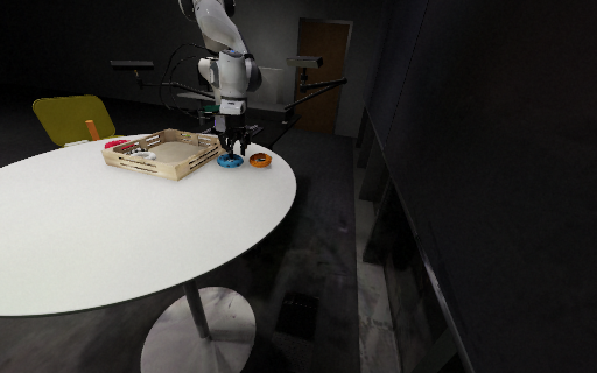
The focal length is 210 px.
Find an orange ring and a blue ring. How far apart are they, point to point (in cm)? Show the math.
Orange ring: pixel (264, 162), depth ~ 82.6 cm
Blue ring: pixel (222, 160), depth ~ 80.0 cm
Gap in the image plane ~ 15.2 cm
Depth gap = 82.6 - 80.0 = 2.6 cm
Distance = sqrt(gap in the image plane**2 + depth gap**2) = sqrt(15.2**2 + 2.6**2) = 15.4 cm
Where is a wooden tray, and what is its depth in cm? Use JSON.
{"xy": [173, 166], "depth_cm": 66.8}
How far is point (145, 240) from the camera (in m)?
0.47
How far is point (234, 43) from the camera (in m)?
0.81
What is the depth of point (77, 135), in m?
1.61
